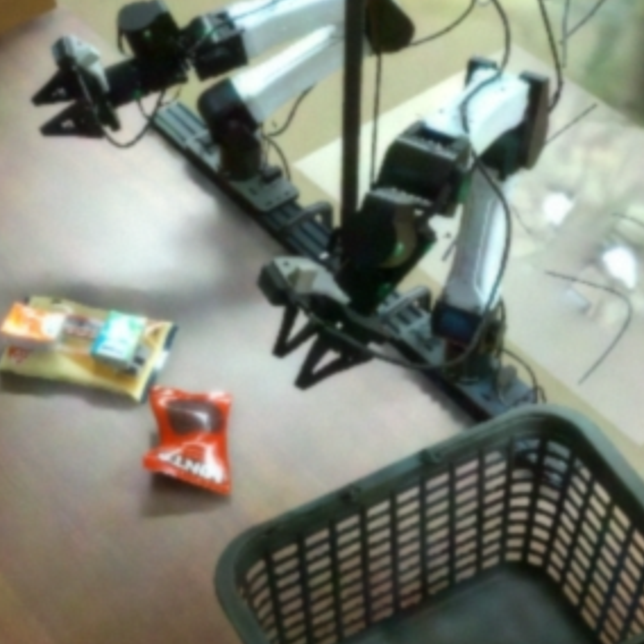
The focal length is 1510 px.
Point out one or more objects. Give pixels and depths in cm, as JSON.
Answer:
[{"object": "green tissue pack", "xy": [107, 348], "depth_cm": 196.9}]

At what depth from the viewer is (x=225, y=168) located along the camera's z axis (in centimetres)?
220.4

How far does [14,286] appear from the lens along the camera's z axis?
2.119 metres

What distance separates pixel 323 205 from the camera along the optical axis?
216.6 centimetres

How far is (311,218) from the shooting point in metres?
2.174

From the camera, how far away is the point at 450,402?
196.6 centimetres

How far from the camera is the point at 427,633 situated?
5.591ft

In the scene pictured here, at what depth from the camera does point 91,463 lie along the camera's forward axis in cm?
190.8

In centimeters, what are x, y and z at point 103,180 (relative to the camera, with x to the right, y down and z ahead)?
(-32.7, -21.3, 226.7)

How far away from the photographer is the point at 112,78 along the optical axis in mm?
2023

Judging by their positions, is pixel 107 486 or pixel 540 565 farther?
pixel 107 486

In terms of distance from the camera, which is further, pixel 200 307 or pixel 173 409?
pixel 200 307

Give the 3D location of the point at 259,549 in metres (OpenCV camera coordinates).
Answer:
(-0.062, 0.226, 1.511)

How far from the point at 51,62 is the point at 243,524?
0.976 m

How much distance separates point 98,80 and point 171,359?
1.253ft

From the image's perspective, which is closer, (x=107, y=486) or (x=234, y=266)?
(x=107, y=486)

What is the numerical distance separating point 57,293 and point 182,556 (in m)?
0.479

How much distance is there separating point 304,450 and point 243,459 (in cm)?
7.8
